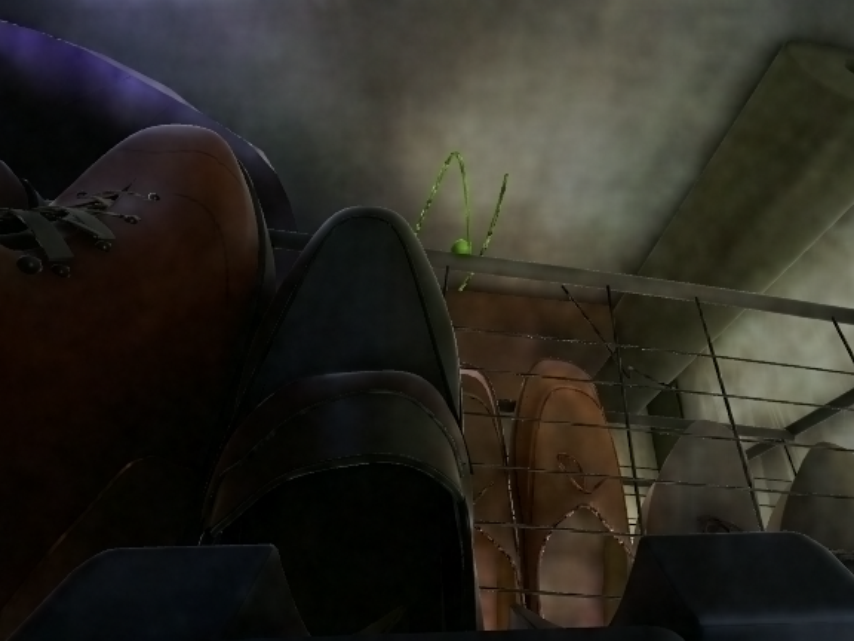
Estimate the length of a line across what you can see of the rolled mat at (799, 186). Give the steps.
Actual size ≈ 13.7 cm
Edge pixels: (723, 138), (843, 214)
Size in the image = √((843 − 723)² + (214 − 138)²) = 142 px
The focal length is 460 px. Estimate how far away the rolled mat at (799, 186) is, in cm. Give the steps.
Distance = focal length × actual size / size in the image = 460 × 13.7 / 142 = 44.4 cm
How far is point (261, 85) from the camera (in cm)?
47.0
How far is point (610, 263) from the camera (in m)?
0.668
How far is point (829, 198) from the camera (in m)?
0.431
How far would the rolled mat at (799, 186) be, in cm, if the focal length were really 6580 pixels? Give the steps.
Distance = focal length × actual size / size in the image = 6580 × 13.7 / 142 = 634.8 cm
